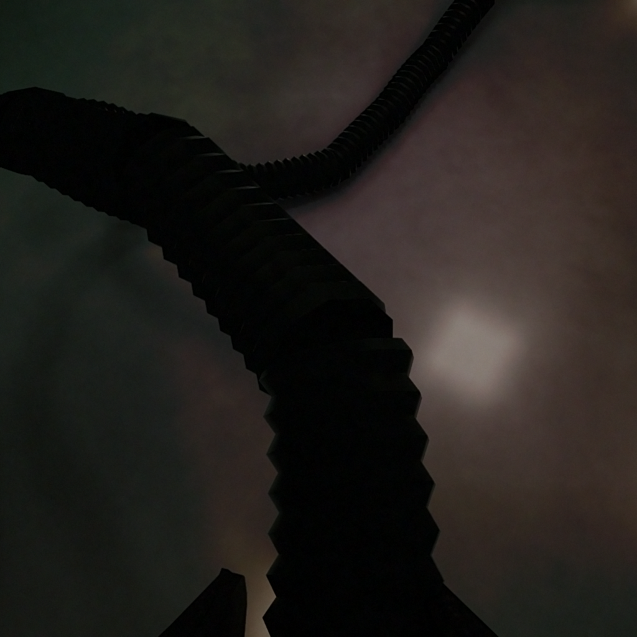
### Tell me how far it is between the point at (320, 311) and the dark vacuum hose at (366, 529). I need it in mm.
Looks like 72 mm.

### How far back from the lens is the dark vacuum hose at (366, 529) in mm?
It's about 100 mm away.

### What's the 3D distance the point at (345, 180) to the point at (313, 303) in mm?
~433 mm

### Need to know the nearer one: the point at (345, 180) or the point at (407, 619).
The point at (407, 619) is closest.

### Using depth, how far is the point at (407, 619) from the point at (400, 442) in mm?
Best guess: 31 mm.

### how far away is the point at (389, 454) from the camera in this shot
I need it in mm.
The camera is 107 mm from the point at (389, 454).

